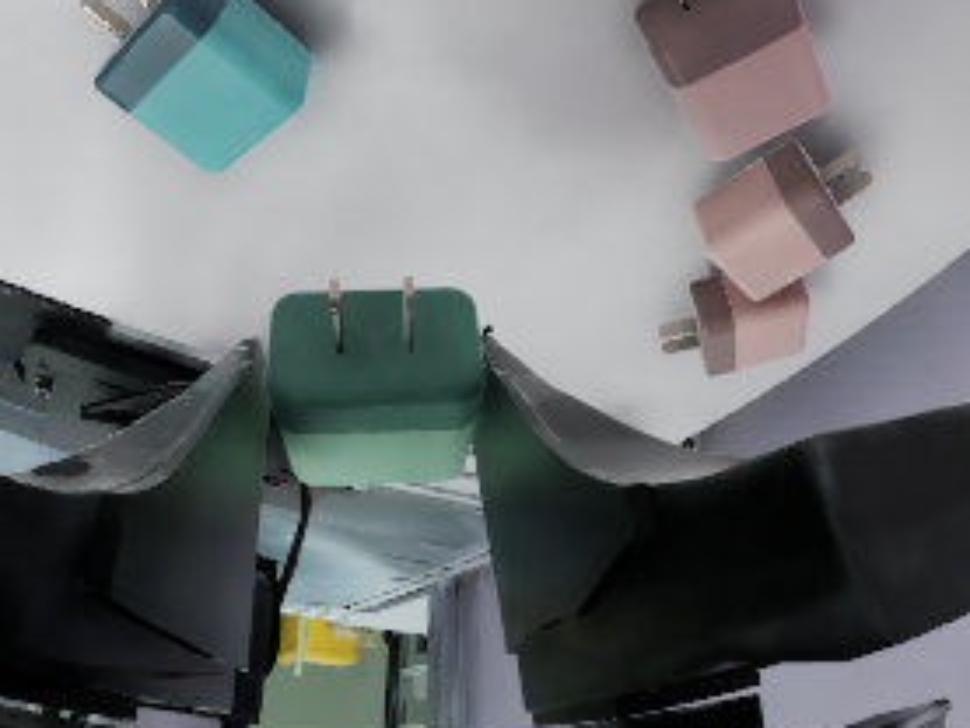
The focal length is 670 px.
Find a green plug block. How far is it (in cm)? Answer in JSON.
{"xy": [344, 372], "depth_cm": 11.9}
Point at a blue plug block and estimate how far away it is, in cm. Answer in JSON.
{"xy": [215, 113], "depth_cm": 16.4}
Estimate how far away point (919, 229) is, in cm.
21.5
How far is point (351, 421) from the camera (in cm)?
12.2
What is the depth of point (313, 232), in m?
0.24
